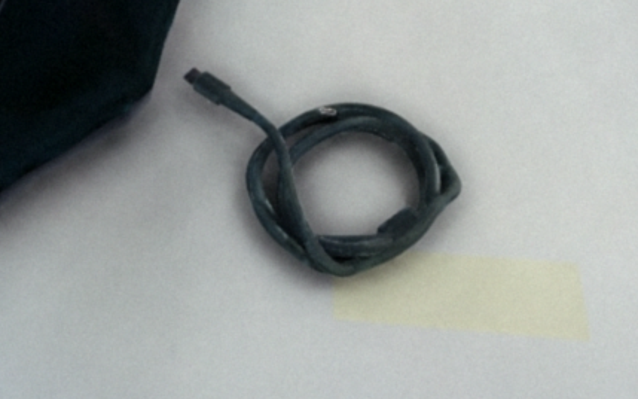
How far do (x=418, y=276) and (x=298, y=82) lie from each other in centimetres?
9.5

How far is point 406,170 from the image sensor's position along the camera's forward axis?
8.42 inches

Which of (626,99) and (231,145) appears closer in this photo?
(231,145)

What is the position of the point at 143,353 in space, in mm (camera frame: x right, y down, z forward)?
(-57, 50, 174)

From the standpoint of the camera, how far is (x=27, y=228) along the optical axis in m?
0.190

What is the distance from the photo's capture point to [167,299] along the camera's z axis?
0.182 metres

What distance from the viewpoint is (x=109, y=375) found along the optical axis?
17.0 cm

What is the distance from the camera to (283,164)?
194 millimetres

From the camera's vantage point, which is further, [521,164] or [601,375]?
[521,164]

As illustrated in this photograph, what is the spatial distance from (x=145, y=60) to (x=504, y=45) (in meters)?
0.158

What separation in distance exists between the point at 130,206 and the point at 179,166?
0.079 ft

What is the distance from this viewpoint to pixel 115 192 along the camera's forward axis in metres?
0.199

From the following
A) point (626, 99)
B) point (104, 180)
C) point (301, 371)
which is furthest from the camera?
point (626, 99)

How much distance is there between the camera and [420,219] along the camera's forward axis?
0.189 m

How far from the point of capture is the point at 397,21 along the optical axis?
0.824ft

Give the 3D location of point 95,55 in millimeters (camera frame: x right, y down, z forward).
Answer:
(-76, -49, 177)

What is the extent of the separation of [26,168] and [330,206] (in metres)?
0.107

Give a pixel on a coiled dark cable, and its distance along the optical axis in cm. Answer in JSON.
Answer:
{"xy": [295, 237], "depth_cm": 19.1}
